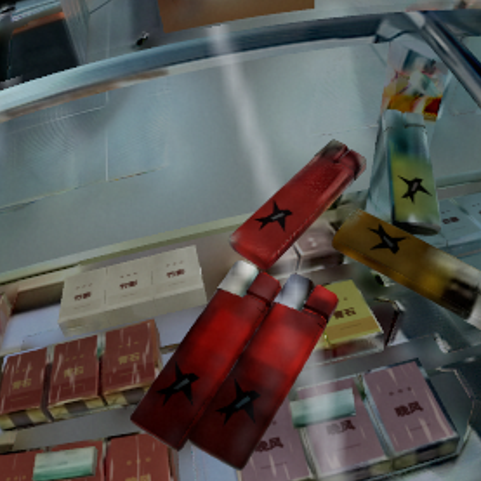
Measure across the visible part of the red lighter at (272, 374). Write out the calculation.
Real size ~ 2.3 cm
Edge pixels: (239, 355), (291, 386)
Apparent size = sqrt((291 - 239)**2 + (386 - 355)**2) = 61 px
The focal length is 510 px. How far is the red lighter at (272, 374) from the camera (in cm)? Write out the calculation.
Distance = focal length * real size / apparent size = 510 * 2.3 / 61 = 19.2 cm
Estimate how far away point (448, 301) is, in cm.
19.9
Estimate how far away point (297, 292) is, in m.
0.204
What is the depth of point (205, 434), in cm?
17.5
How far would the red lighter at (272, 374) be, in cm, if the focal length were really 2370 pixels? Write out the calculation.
Distance = focal length * real size / apparent size = 2370 * 2.3 / 61 = 89.4 cm
